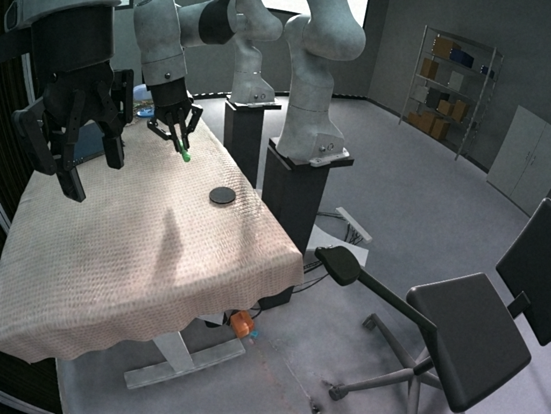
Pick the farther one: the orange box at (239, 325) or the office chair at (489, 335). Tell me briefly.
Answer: The orange box lies farther out.
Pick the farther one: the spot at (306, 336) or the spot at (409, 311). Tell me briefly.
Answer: The spot at (306, 336) lies farther out.
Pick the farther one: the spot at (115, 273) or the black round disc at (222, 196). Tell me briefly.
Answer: The black round disc at (222, 196) lies farther out.
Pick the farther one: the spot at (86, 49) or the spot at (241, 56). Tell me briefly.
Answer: The spot at (241, 56) lies farther out.
